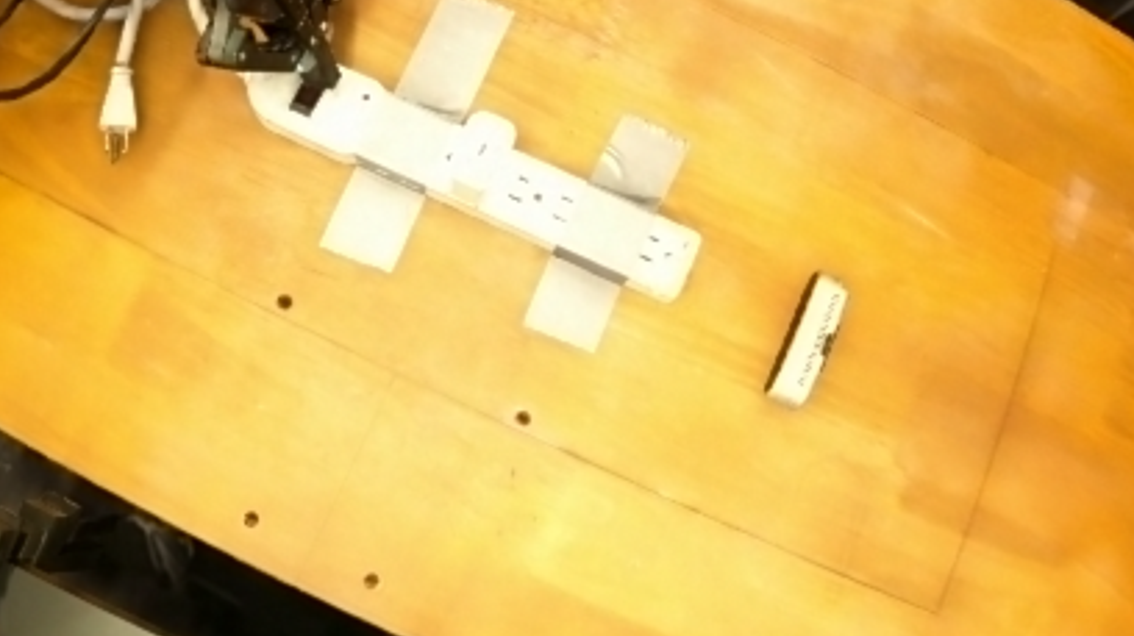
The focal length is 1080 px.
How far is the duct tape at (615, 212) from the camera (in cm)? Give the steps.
True span: about 15.0 cm
Edge pixels: (556, 338), (656, 125)
Span in pixels = sqrt((656 - 556)^2 + (338 - 125)^2) = 235 px
Distance = focal length * true span / span in pixels = 1080 * 15.0 / 235 = 68.9 cm
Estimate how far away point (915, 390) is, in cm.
65.6
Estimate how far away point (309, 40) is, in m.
0.580
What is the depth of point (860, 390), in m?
0.653
